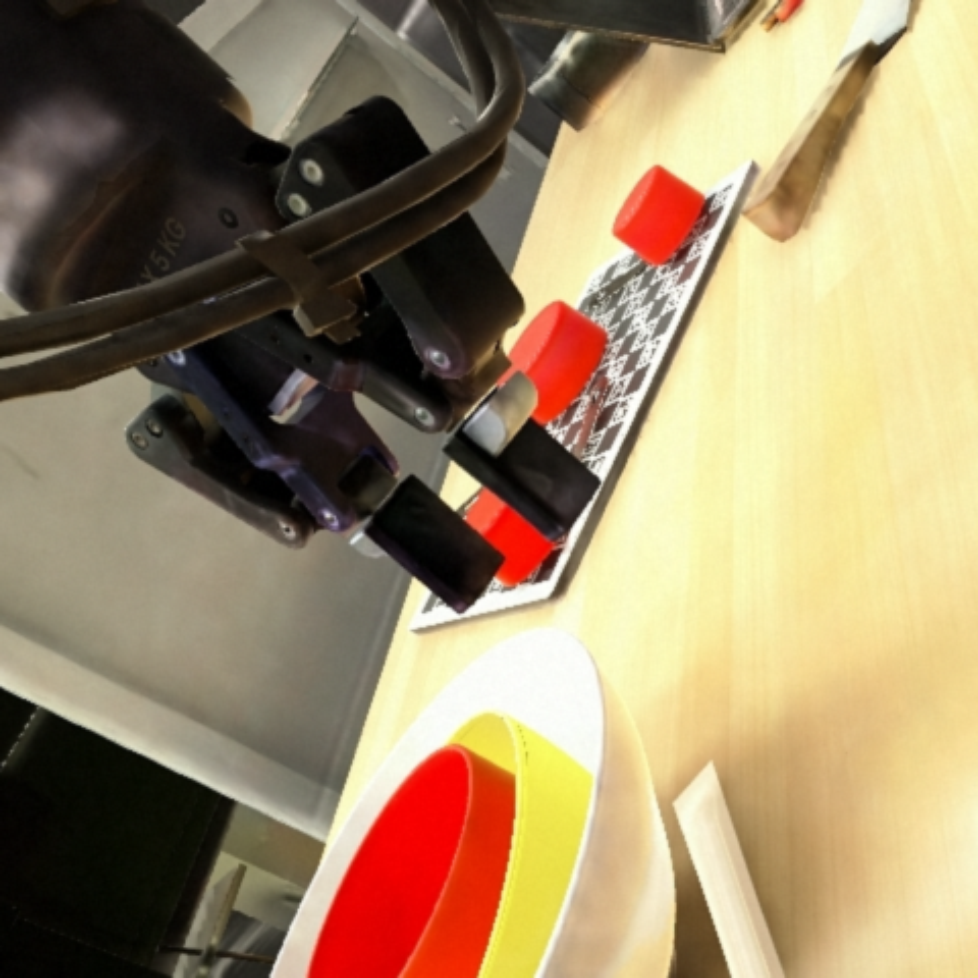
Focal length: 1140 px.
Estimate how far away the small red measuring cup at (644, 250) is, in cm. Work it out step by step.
Real size ≈ 3.8 cm
Endpoints: (611, 228), (663, 263)
Apparent size = √((663 − 611)² + (263 − 228)²) = 63 px
Depth = focal length × real size / apparent size = 1140 × 3.8 / 63 = 68.8 cm
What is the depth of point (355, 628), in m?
0.950
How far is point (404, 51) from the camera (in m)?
1.647
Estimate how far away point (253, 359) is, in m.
0.282
